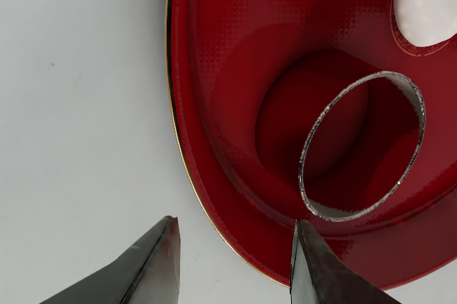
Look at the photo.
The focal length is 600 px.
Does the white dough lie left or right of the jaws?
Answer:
right
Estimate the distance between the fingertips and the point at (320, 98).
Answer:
~10 cm
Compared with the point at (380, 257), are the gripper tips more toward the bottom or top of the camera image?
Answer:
top
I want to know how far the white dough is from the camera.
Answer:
~27 cm
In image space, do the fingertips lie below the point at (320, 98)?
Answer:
yes
